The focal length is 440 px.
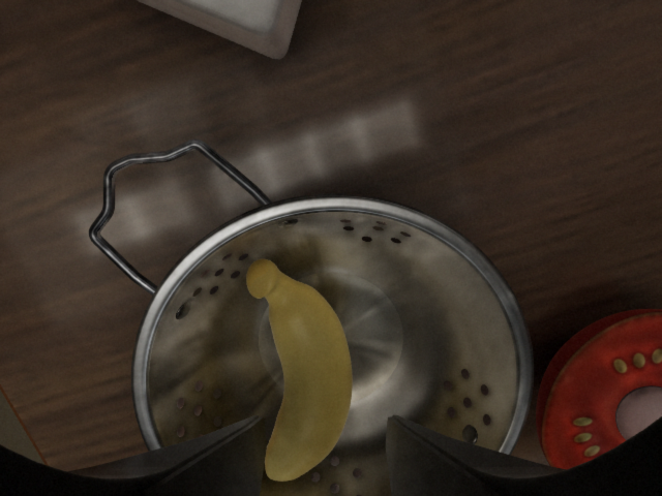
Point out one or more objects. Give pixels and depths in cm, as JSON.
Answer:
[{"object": "yellow banana", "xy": [320, 374], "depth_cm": 12.1}]

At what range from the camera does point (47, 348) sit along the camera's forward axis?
144 mm

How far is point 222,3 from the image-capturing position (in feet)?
0.29

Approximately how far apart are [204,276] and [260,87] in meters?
0.06

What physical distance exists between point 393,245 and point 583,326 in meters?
0.08

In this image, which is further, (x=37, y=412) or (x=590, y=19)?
(x=37, y=412)

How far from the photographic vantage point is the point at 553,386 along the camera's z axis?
125mm

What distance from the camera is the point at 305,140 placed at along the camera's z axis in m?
0.13

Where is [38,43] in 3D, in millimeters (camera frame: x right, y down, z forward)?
(-80, -56, 122)

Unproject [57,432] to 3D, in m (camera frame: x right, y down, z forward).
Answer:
(-0.094, 0.063, 0.152)

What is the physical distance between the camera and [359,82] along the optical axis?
126mm

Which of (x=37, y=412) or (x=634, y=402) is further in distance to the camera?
(x=37, y=412)

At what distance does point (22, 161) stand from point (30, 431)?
0.09m

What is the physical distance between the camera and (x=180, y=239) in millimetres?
136

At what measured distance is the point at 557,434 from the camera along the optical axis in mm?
126

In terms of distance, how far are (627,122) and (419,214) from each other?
80 millimetres

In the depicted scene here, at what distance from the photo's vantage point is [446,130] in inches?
5.12
